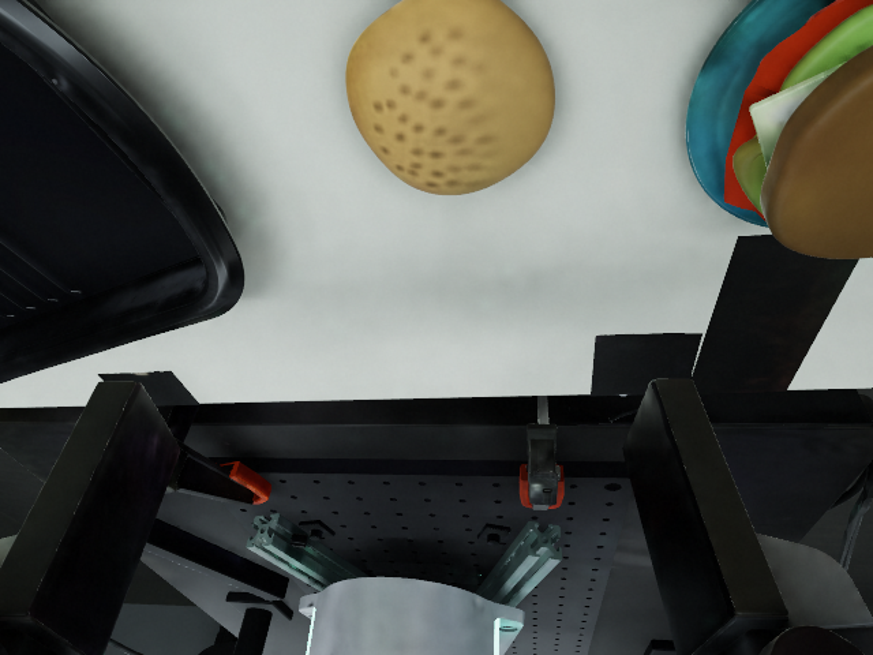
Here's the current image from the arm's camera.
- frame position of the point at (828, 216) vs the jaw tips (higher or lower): higher
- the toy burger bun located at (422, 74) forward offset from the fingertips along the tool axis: 10 cm
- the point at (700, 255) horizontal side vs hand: right
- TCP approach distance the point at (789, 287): 11 cm
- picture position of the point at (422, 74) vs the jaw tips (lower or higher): higher
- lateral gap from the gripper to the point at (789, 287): right by 16 cm
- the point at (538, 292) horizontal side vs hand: right
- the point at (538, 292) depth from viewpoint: 26 cm
